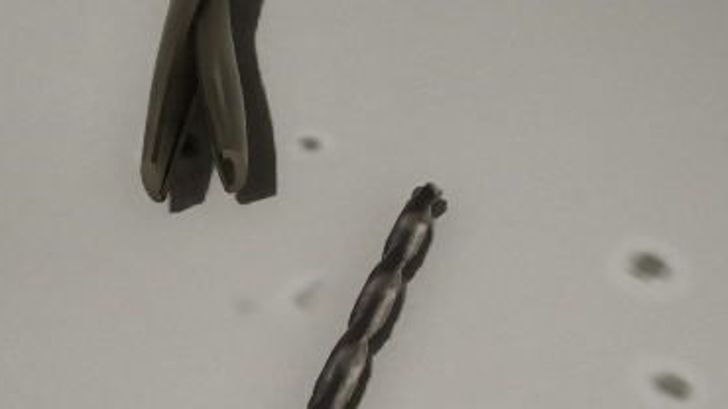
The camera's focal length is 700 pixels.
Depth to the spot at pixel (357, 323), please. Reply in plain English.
The spot at pixel (357, 323) is at a depth of 10.5 centimetres.
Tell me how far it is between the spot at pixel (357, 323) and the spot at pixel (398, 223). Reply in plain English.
Measured in 3D, the distance from the spot at pixel (357, 323) to the spot at pixel (398, 223) is 2.1 centimetres.
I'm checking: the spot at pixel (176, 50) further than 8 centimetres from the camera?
Yes
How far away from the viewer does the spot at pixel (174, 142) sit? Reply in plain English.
Measured from the camera, the spot at pixel (174, 142) is 13.0 centimetres away.
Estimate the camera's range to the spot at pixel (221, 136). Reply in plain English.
Measured from the camera, the spot at pixel (221, 136) is 11.5 centimetres away.
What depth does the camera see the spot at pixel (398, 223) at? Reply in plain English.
The depth of the spot at pixel (398, 223) is 12.0 centimetres.
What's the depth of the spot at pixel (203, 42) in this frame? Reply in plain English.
The distance from the camera to the spot at pixel (203, 42) is 12.8 centimetres.
